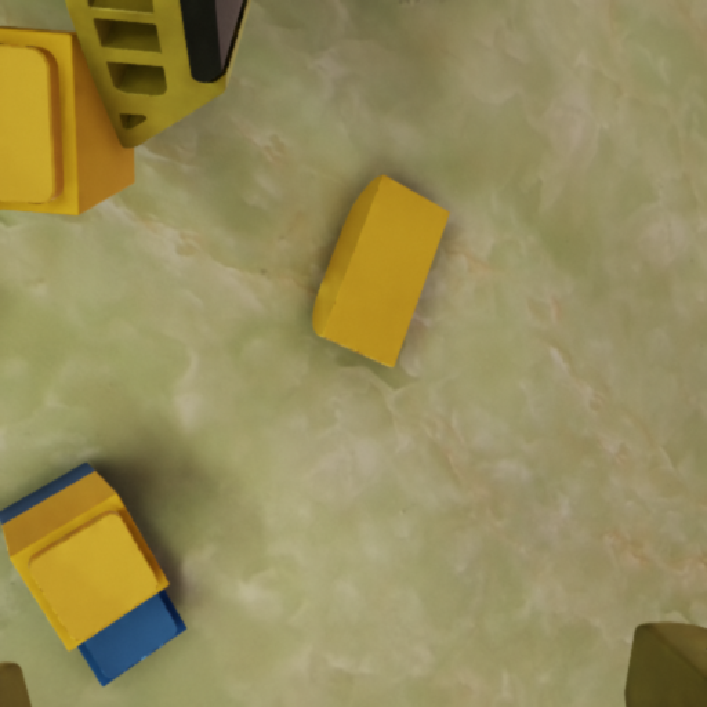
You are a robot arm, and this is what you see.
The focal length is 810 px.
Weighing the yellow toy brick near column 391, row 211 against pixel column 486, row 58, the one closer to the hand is the yellow toy brick near column 391, row 211.
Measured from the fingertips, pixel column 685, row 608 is 37 cm away.
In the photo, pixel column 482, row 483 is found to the right of the gripper.
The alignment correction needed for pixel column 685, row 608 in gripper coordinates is 18 cm right and 22 cm down.
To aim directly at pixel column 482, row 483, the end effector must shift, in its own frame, down.
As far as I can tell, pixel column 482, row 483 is 35 cm from the camera.
